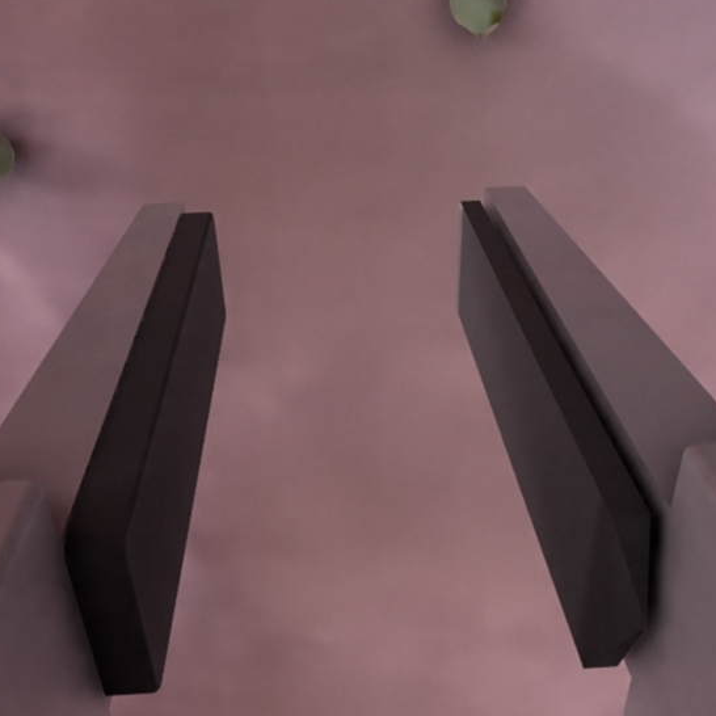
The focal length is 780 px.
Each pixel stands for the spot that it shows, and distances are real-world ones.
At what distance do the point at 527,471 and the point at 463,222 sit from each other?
0.029 m

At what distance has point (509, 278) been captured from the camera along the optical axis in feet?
0.206

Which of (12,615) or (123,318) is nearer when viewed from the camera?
(12,615)

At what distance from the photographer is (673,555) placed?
0.040 m

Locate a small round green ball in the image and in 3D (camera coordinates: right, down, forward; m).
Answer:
(467,5), at (0.026, -0.085, 0.184)

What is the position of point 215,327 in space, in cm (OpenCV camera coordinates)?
(-1.4, -0.3, 7.5)

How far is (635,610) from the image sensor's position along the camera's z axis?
0.042 metres

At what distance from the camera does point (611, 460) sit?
0.044 metres

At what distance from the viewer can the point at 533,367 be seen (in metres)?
0.053

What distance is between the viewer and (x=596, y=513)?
0.043m

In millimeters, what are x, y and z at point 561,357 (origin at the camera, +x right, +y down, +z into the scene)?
(14, 0, 53)

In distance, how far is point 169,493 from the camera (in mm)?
51

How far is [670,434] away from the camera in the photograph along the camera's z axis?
0.044 meters

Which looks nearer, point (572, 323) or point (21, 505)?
point (21, 505)

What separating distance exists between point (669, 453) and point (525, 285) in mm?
22

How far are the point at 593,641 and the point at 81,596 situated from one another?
0.092 feet
